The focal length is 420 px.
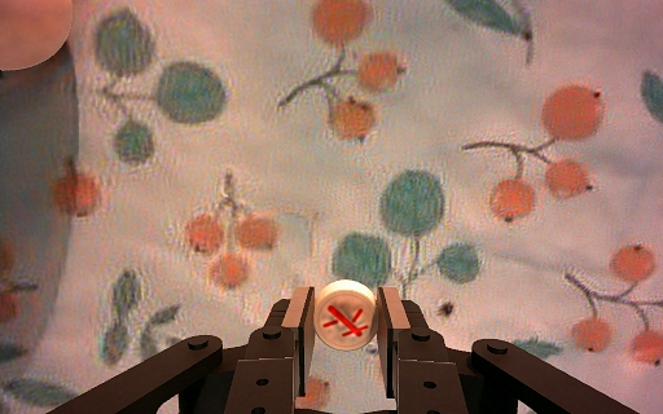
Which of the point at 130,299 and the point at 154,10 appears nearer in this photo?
the point at 154,10

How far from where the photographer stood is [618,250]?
0.697 ft

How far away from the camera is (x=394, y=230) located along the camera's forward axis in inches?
8.53

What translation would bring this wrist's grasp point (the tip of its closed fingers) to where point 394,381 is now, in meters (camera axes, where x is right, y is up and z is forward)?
(0.012, -0.008, -0.034)

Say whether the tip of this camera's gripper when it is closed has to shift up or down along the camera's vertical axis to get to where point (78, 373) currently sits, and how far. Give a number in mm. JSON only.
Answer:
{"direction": "down", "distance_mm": 53}

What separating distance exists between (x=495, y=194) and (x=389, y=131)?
0.063 m

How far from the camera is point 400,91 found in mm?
206

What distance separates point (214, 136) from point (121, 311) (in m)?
0.110

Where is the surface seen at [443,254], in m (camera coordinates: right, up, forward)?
(0.058, -0.025, 0.218)

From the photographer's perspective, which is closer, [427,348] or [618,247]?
[427,348]

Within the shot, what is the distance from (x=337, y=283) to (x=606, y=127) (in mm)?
156

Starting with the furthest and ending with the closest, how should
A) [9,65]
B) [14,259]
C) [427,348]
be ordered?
[14,259] → [9,65] → [427,348]

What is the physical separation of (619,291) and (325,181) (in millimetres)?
162

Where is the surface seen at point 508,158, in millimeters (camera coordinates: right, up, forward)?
(88, 24, 208)

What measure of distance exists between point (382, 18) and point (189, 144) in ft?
0.375

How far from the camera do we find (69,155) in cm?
21.7

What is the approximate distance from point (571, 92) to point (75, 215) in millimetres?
260

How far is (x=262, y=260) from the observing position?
0.222 m

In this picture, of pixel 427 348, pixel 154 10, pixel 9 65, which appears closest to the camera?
pixel 427 348

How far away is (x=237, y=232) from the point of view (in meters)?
0.220

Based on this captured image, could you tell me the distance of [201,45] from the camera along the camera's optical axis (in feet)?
0.675

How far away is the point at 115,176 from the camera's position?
0.218 metres

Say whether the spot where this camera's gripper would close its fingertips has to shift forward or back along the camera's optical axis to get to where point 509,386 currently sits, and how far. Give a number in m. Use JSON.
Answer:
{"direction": "back", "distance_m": 0.057}

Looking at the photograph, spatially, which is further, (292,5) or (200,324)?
(200,324)

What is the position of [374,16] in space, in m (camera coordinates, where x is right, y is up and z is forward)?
(0.021, 0.092, 0.201)

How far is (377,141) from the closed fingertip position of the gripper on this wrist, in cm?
9.6

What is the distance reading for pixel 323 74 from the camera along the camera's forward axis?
206 millimetres
